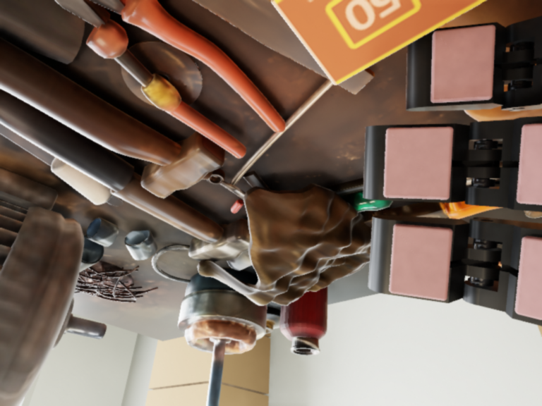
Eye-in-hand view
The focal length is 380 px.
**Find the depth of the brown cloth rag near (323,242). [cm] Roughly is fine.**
34 centimetres

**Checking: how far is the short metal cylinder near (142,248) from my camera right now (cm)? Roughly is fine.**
42 centimetres

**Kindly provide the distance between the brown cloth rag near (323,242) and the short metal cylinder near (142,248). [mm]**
203 millimetres

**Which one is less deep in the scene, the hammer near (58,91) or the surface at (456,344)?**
the hammer near (58,91)

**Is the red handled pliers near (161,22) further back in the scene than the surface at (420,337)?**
nope

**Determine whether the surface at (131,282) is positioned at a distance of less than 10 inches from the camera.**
nope

